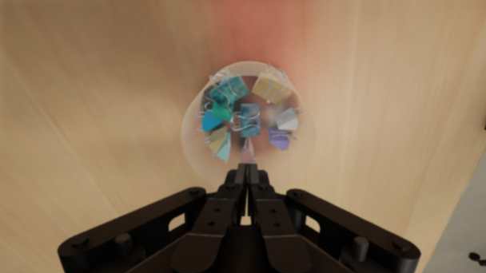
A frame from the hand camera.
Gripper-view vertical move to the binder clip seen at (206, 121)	up
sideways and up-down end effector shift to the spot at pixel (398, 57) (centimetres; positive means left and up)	(-12.6, 8.6)
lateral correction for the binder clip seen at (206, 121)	left
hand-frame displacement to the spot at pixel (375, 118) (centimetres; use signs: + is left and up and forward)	(-12.3, 3.4, 6.6)
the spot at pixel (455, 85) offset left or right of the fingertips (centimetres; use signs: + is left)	-18.6
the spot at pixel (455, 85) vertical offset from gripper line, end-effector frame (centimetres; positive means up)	6.4
